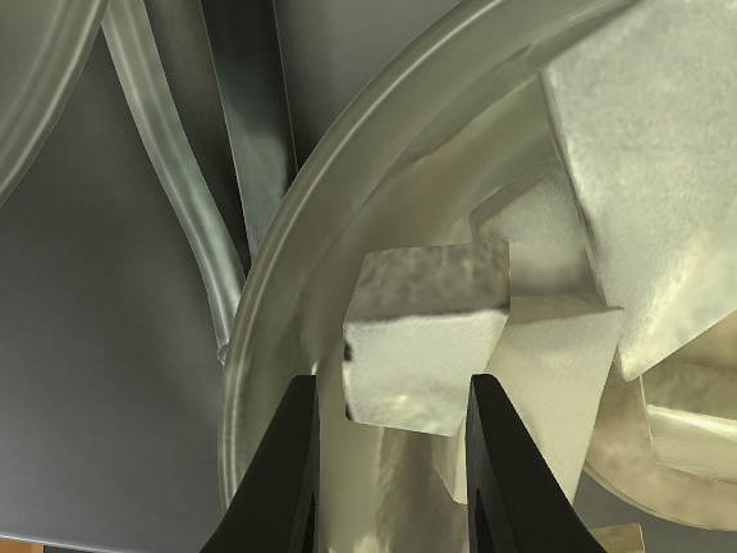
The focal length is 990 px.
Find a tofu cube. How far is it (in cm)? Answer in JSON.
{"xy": [420, 374], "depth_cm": 17.0}
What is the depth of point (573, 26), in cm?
16.2
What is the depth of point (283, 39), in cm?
21.4
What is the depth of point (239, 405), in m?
0.153
